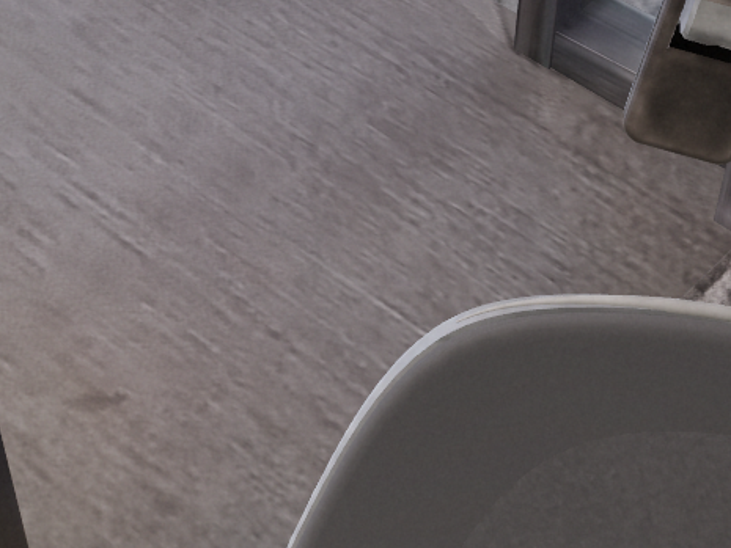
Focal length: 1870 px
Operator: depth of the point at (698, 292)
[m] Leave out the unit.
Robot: 1.89
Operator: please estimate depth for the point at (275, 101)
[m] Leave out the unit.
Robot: 2.06
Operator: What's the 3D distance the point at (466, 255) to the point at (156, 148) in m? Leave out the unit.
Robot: 0.36
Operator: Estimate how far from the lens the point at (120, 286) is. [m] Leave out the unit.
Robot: 1.89
